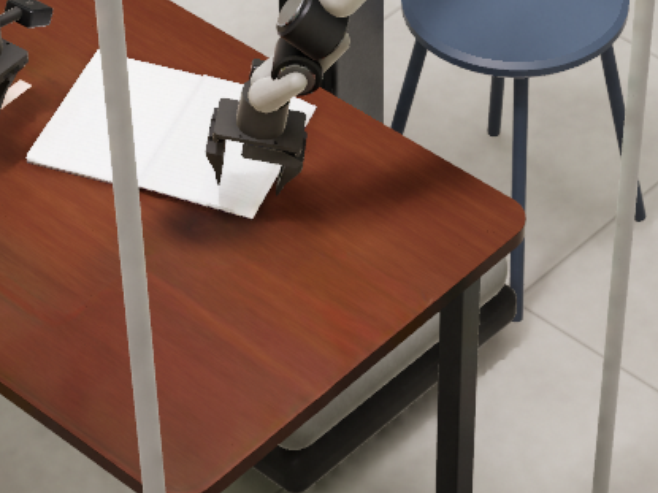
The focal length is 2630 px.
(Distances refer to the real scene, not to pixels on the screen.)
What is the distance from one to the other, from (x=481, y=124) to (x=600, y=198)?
255 mm

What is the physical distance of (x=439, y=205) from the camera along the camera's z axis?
308.9cm

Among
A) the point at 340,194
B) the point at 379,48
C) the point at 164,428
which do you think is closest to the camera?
the point at 164,428

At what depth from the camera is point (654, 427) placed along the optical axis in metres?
3.825

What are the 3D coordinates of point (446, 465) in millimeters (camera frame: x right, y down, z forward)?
(150, 280, 3363)

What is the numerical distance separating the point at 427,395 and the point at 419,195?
824 mm

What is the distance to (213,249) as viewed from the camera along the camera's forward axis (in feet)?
9.977

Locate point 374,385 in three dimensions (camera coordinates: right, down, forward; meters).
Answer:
(0.064, 0.195, 3.685)

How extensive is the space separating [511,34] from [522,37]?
17 millimetres

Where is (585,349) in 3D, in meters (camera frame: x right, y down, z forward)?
(0.384, 0.154, 3.938)

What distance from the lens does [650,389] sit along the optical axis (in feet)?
12.724

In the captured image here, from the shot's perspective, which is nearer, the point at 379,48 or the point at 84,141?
the point at 84,141

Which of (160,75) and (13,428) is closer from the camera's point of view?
(160,75)

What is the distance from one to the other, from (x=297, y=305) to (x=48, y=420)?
12.48 inches

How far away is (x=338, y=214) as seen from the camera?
308.0cm

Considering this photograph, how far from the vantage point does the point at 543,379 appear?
3895 millimetres

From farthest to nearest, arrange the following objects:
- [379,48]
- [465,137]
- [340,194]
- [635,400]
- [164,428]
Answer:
[465,137]
[635,400]
[379,48]
[340,194]
[164,428]

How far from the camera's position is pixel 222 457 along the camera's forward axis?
281.2 centimetres

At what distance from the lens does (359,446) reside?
3.723m

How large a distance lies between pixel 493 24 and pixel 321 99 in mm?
606

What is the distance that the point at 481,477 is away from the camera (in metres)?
3.759

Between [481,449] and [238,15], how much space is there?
1062 mm

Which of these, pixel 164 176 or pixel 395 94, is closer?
pixel 164 176
